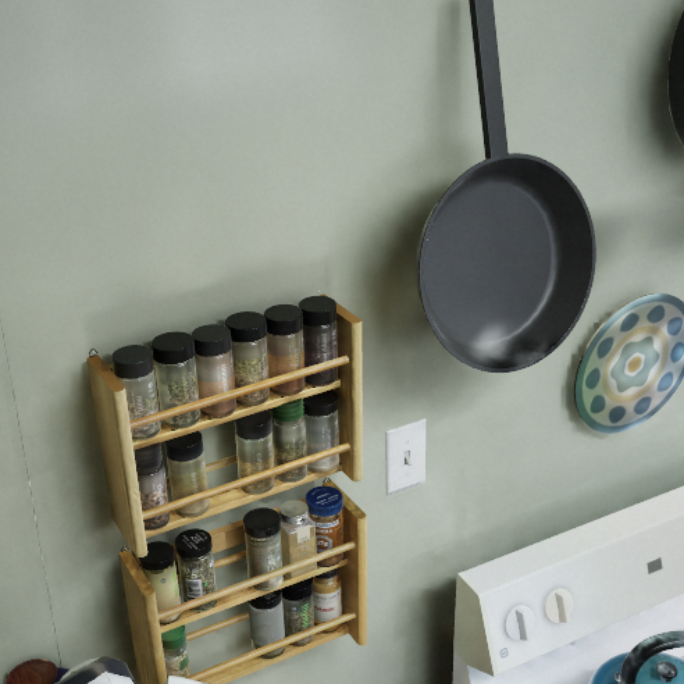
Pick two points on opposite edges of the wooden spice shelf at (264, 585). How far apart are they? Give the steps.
True size ≈ 33.5 cm
Endpoints: (130, 627), (366, 554)
Size in the image = √((366 - 130)² + (627 - 554)²) = 247 px
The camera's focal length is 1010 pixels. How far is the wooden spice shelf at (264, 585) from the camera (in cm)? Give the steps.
Depth = focal length · true size / size in the image = 1010 · 33.5 / 247 = 137.0 cm
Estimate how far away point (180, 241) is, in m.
1.176
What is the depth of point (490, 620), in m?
1.480
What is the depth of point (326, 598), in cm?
144.0
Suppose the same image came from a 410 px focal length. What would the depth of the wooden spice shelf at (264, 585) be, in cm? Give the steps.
Depth = focal length · true size / size in the image = 410 · 33.5 / 247 = 55.6 cm
